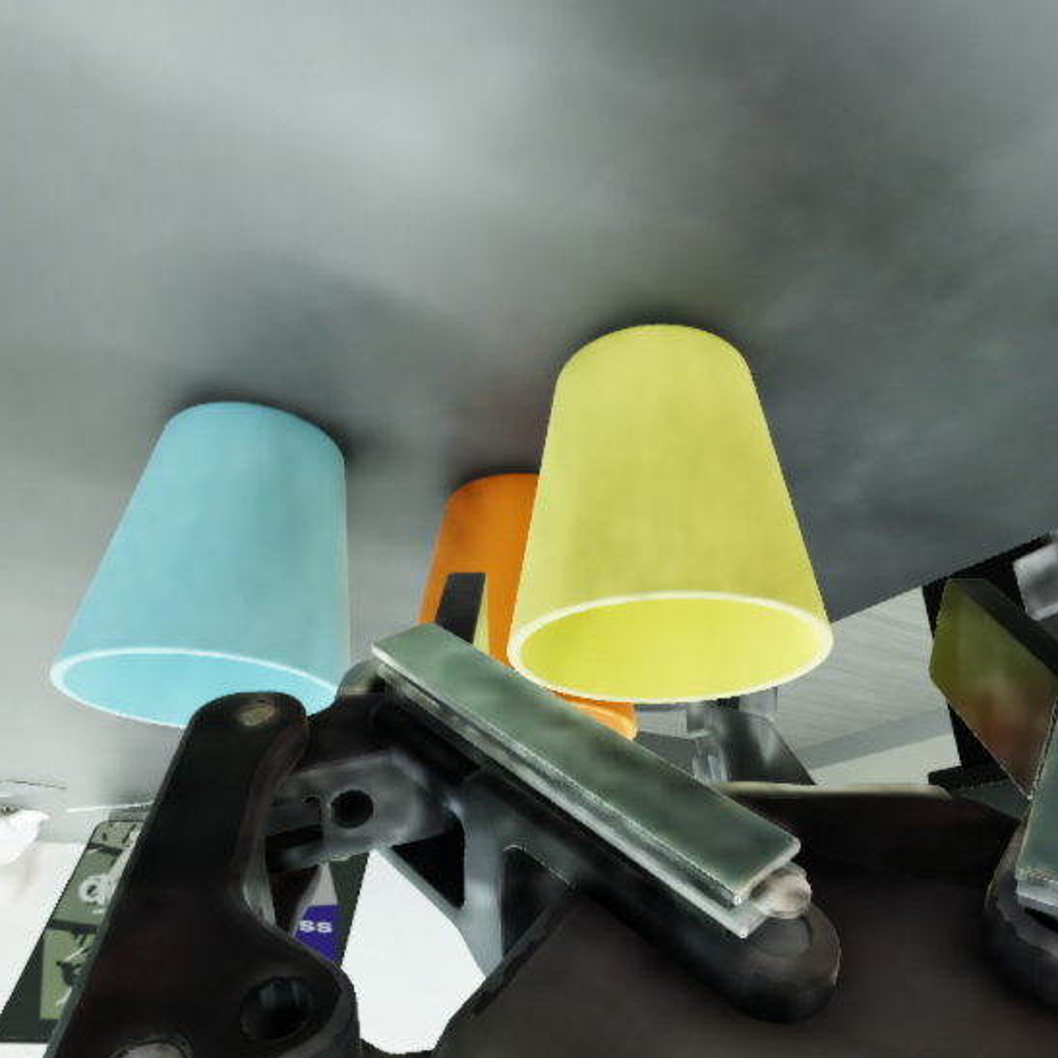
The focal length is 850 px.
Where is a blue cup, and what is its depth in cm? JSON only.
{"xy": [184, 567], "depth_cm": 21.6}
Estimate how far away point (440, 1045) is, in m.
0.070
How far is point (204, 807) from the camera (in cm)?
9.0
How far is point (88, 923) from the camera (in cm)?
79.0
